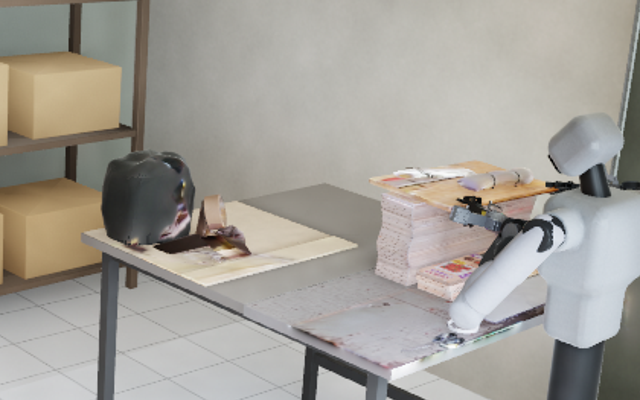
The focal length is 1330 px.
Could you work out the distance between the spot at pixel 343,169 and the spot at pixel 538,142 (centimeters)? Round it. Digits only.
Answer:
99
Say the depth of the spot at pixel 538,142. Give it in centimeters. Round it. Digits only.
Answer:
481
Say the depth of the spot at pixel 508,57. Give it in centimeters. Round it. Digits only.
Answer:
484
distance camera the spot at pixel 276,262
Give it in centimeters. Round it. Digits only.
Answer:
392
